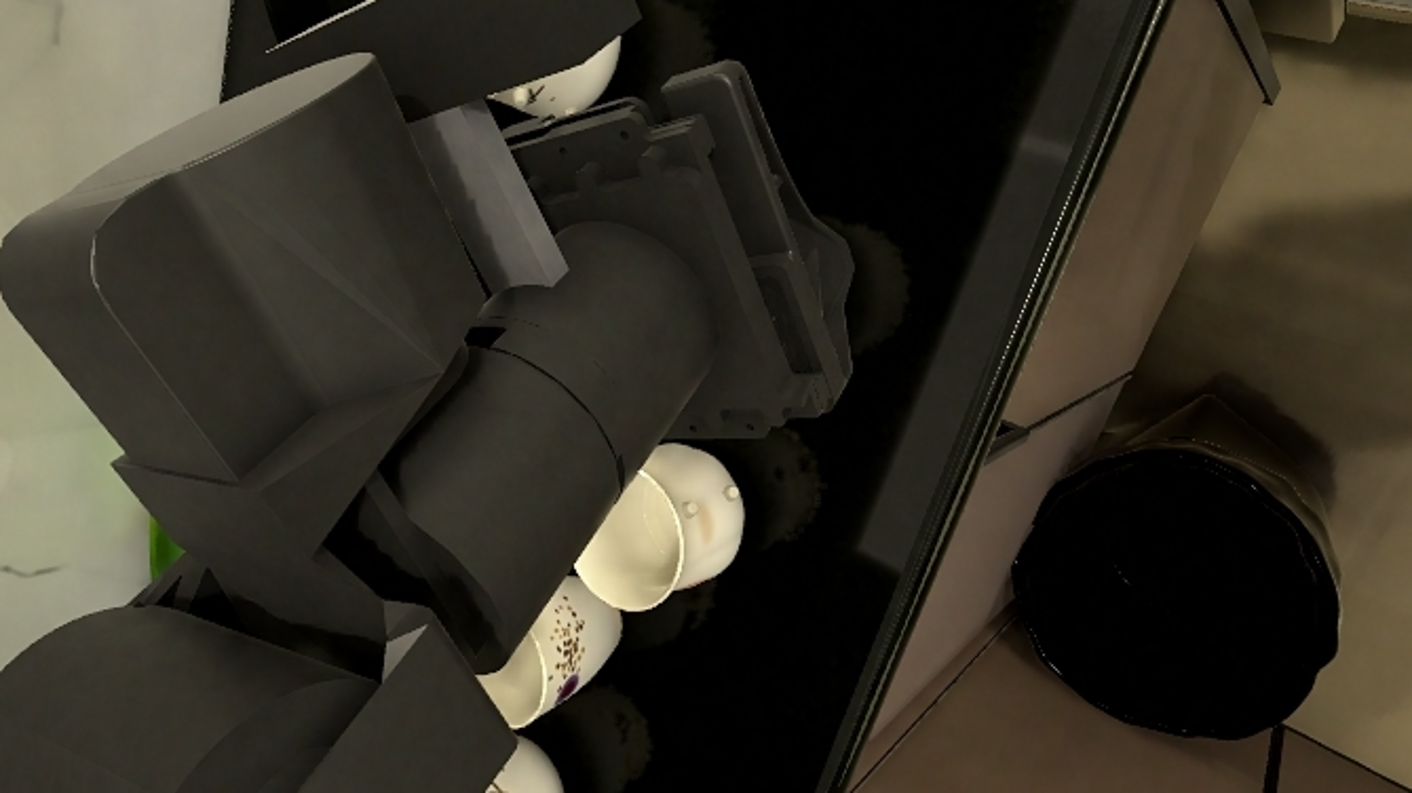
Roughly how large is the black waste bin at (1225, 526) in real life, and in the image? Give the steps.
Actual size: about 32.2 cm
Edge pixels: (1085, 699), (1293, 462)
Size in pixels = sqrt((1293 - 1085)^2 + (699 - 462)^2) = 315 px
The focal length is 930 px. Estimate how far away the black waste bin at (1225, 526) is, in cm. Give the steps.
Distance from the camera = focal length * actual size / size in pixels = 930 * 32.2 / 315 = 95.1 cm
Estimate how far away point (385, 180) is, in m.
0.15
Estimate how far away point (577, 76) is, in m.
0.43
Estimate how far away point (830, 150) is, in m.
0.40
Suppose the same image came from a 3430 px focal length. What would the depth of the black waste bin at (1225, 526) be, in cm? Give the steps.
Distance from the camera = focal length * actual size / size in pixels = 3430 * 32.2 / 315 = 350.6 cm
